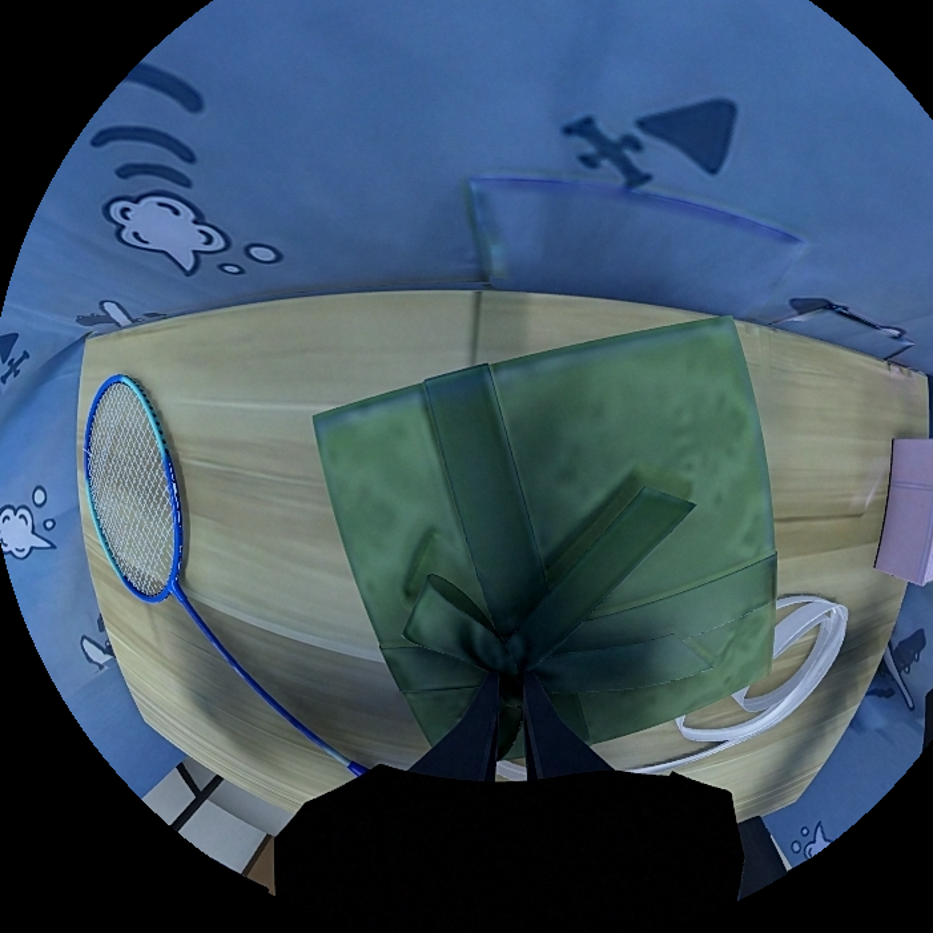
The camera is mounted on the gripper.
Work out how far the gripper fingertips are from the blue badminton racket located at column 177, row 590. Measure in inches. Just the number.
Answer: 12.1
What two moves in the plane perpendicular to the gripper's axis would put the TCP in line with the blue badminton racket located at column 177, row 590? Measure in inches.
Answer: left 11.4, down 2.6
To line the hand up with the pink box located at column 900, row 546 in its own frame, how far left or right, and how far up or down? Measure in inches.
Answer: right 13.6, down 1.1
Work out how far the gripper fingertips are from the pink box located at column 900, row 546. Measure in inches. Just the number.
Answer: 13.9
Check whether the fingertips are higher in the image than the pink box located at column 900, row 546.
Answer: no
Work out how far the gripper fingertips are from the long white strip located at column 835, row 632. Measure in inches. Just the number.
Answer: 12.4
